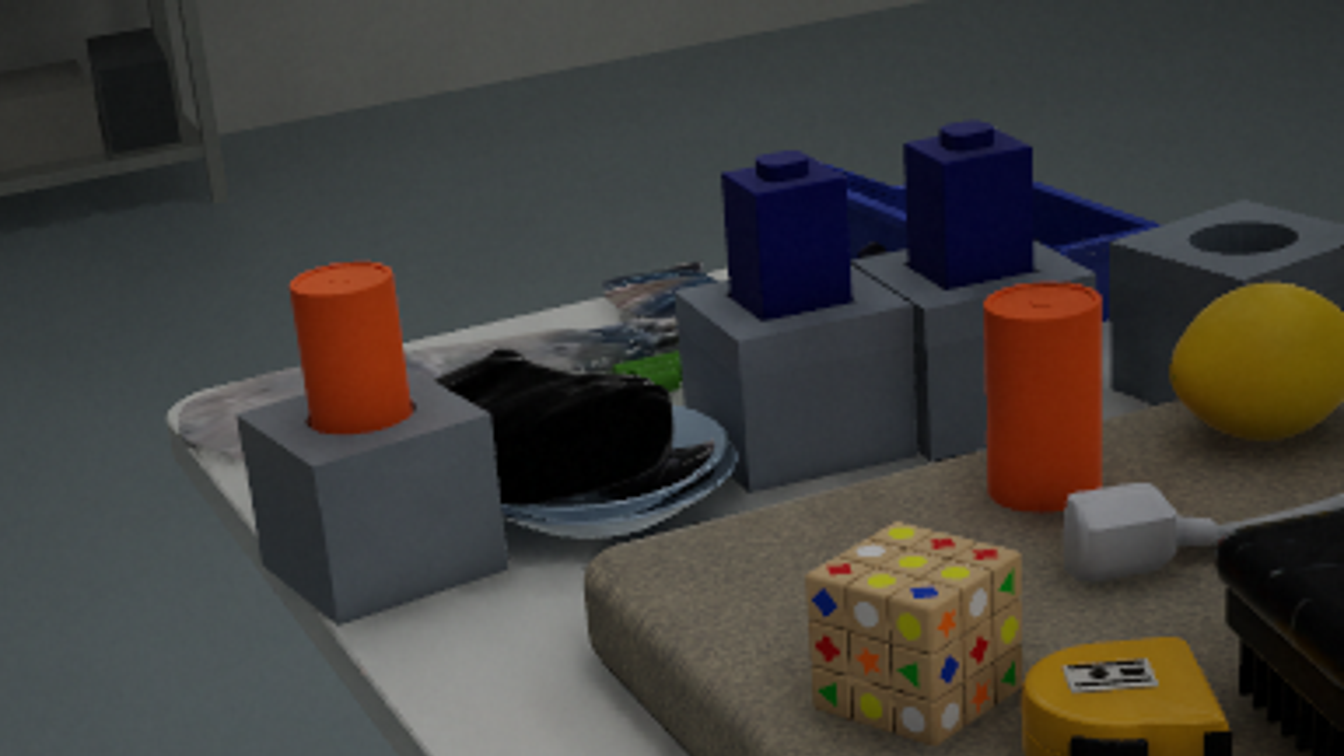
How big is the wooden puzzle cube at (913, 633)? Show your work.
Physical span ~ 7.7 cm
Edges: (809, 633), (1021, 633)
Span in pixels = 1021 - 809 = 212 px
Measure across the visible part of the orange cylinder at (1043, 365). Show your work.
Physical span ~ 9.6 cm
Edges: (1043, 284), (1043, 510)
Span in pixels = 510 - 284 = 226 px
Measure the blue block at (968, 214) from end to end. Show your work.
Physical span ~ 8.0 cm
Edges: (966, 122), (971, 286)
Span in pixels = sqrt((971 - 966)**2 + (286 - 122)**2) = 164 px
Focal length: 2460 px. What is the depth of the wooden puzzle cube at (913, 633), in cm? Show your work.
Distance = focal length * physical span / span in pixels = 2460 * 7.7 / 212 = 89.3 cm
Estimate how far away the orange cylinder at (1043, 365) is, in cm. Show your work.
Distance = focal length * physical span / span in pixels = 2460 * 9.6 / 226 = 104.5 cm
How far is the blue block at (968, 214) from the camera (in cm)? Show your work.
Distance = focal length * physical span / span in pixels = 2460 * 8.0 / 164 = 120.0 cm
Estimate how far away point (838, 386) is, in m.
1.22
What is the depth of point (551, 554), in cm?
119.2
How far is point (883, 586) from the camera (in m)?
0.88
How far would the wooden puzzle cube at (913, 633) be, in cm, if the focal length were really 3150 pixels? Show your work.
Distance = focal length * physical span / span in pixels = 3150 * 7.7 / 212 = 114.4 cm
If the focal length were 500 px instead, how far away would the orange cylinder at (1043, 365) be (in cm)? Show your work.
Distance = focal length * physical span / span in pixels = 500 * 9.6 / 226 = 21.2 cm
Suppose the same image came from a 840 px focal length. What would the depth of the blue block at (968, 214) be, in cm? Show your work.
Distance = focal length * physical span / span in pixels = 840 * 8.0 / 164 = 41.0 cm
